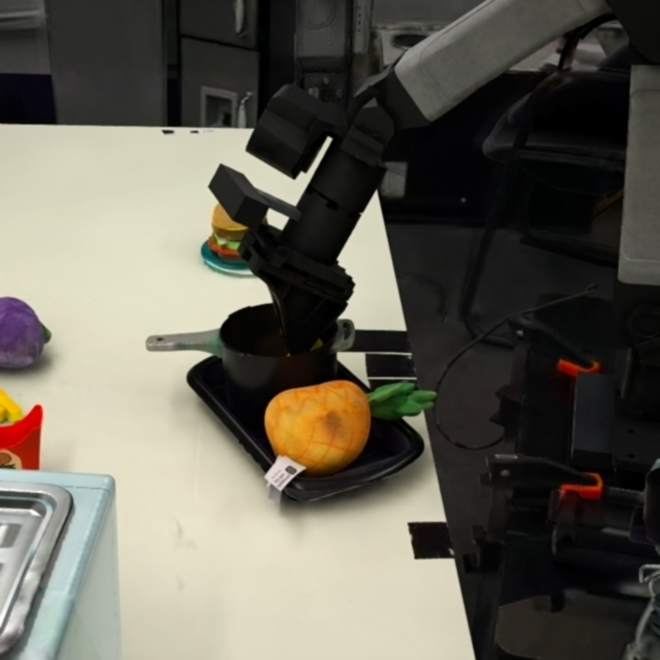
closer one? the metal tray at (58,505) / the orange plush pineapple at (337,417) metal tray
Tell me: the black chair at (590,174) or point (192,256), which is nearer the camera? point (192,256)
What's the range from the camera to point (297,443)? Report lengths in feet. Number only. 3.7
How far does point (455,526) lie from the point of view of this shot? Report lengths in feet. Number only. 7.8
